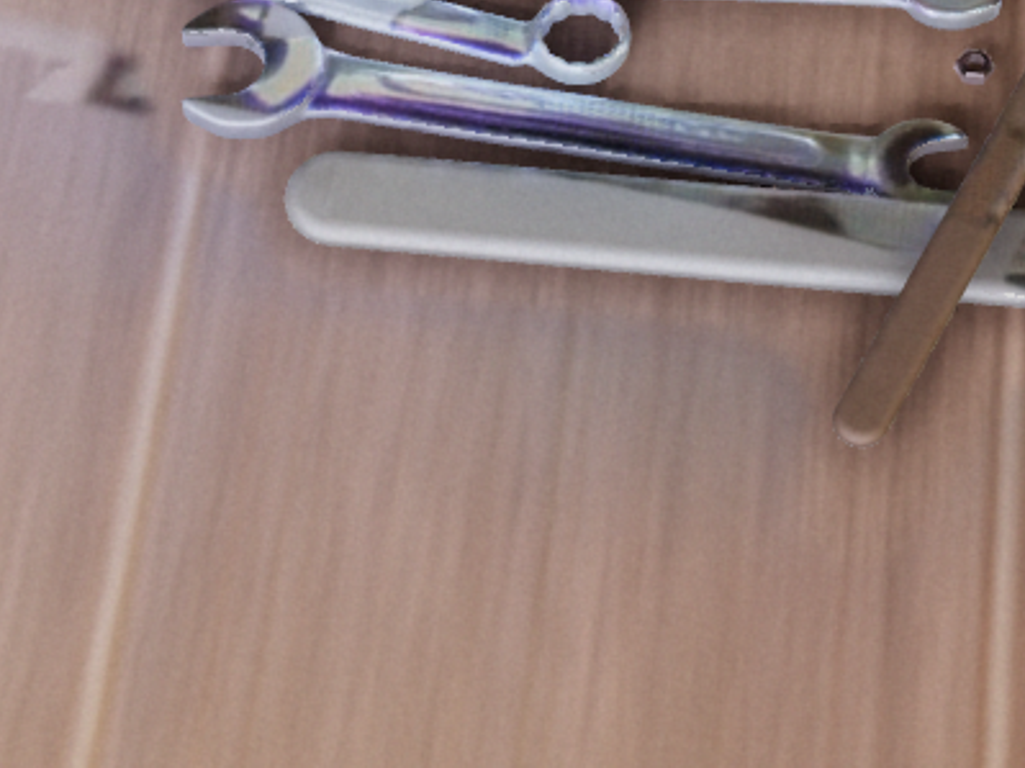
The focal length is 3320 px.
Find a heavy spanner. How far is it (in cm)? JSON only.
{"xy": [689, 229], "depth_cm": 58.5}
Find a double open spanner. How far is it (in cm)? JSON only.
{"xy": [646, 137], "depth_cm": 59.9}
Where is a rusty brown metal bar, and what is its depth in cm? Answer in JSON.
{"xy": [1010, 147], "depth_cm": 58.6}
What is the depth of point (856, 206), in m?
0.586
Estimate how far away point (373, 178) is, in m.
0.594
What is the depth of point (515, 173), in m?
0.593
